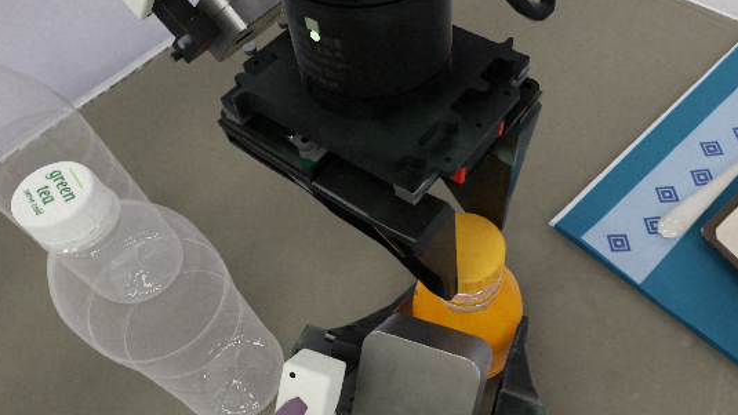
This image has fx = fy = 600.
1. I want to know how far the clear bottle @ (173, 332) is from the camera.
0.269 meters.
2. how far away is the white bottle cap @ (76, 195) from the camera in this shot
It's roughly 0.228 meters from the lens.
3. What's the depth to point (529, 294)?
It's roughly 0.401 meters from the lens.
